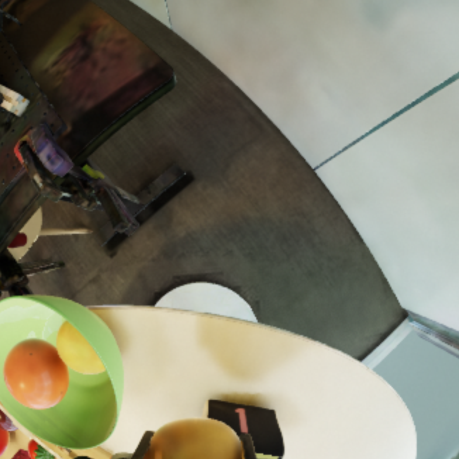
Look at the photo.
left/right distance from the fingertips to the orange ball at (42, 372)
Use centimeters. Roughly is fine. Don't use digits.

left: fourteen centimetres

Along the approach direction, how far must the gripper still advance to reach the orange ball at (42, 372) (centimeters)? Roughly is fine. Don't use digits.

four centimetres

